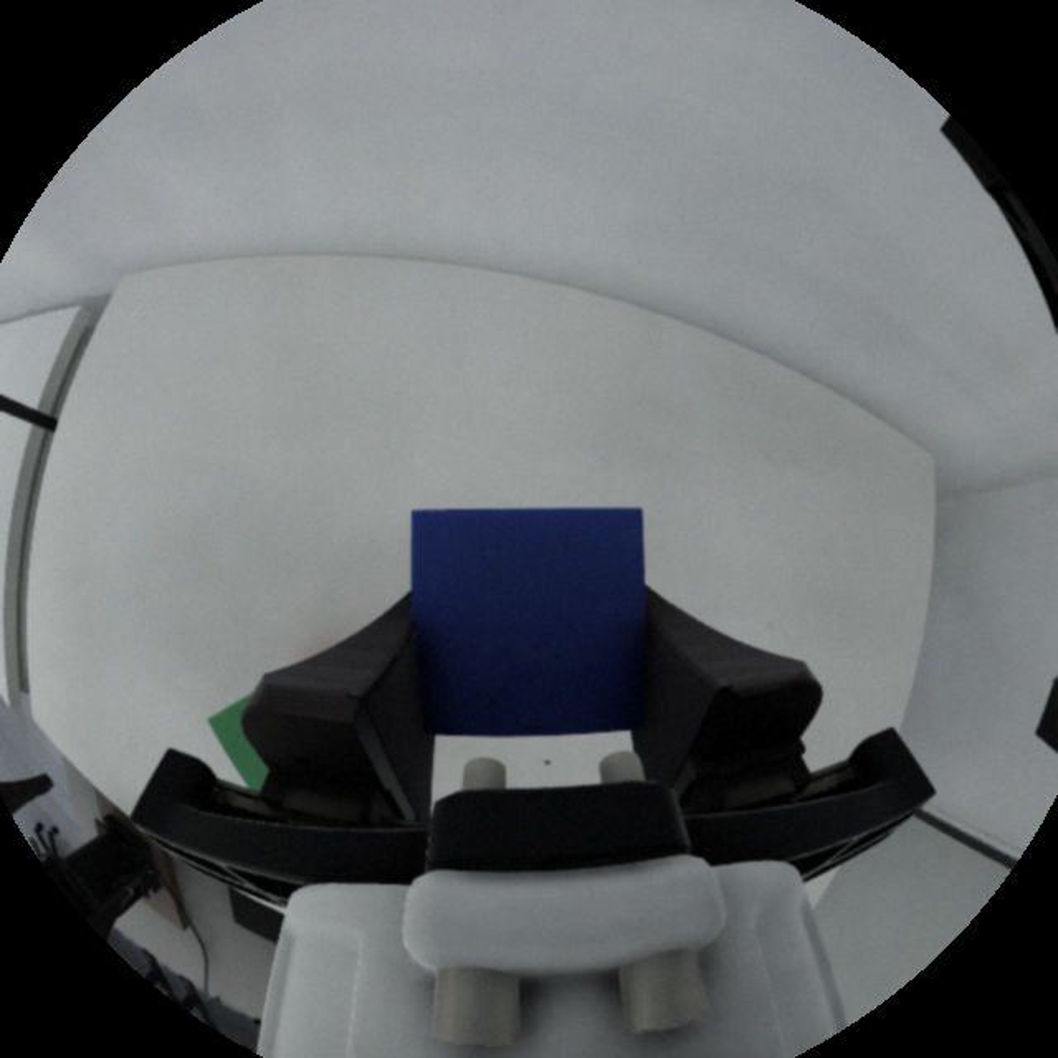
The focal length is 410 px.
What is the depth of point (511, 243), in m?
0.24
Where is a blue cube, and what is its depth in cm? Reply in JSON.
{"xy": [516, 581], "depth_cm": 8.4}
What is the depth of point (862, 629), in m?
0.26
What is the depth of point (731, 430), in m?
0.27
